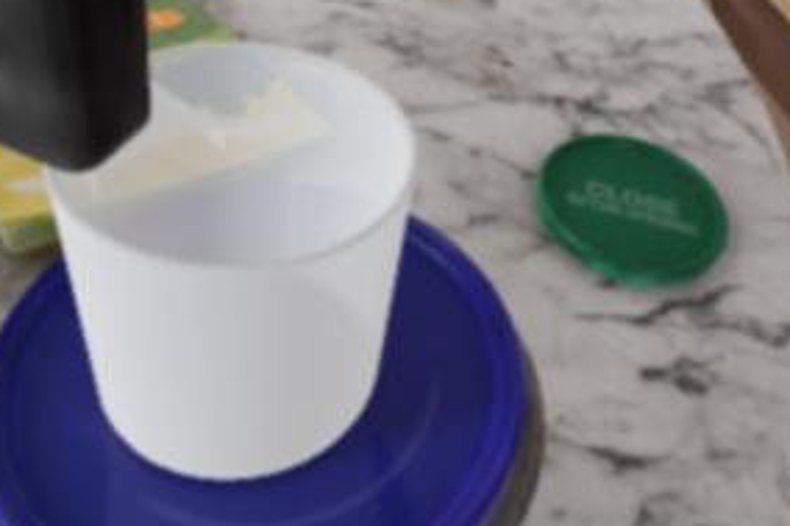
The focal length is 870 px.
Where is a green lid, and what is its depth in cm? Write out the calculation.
Location: (605, 179)
Endpoints: (542, 165), (722, 255)
Size in the image = √((722 - 542)² + (255 - 165)²) = 201 px
True size ≈ 8.6 cm
Distance = focal length · true size / size in the image = 870 · 8.6 / 201 = 37.2 cm
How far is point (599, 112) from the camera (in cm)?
43.7
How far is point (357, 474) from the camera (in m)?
0.134
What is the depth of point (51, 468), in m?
0.126
